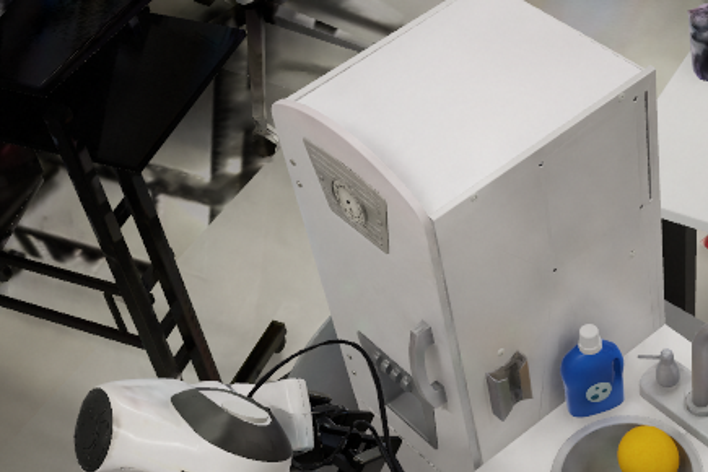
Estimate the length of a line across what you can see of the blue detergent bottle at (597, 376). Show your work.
Real size ≈ 6.9 cm
Edge pixels: (563, 383), (623, 372)
Size in pixels = √((623 − 563)² + (383 − 372)²) = 61 px
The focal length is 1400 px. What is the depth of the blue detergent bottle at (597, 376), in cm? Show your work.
Distance from the camera = focal length × real size / size in pixels = 1400 × 6.9 / 61 = 158.4 cm
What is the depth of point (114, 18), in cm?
212.8
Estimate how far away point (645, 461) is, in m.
1.51
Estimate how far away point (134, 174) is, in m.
2.23
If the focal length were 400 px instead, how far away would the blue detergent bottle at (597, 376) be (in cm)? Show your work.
Distance from the camera = focal length × real size / size in pixels = 400 × 6.9 / 61 = 45.2 cm
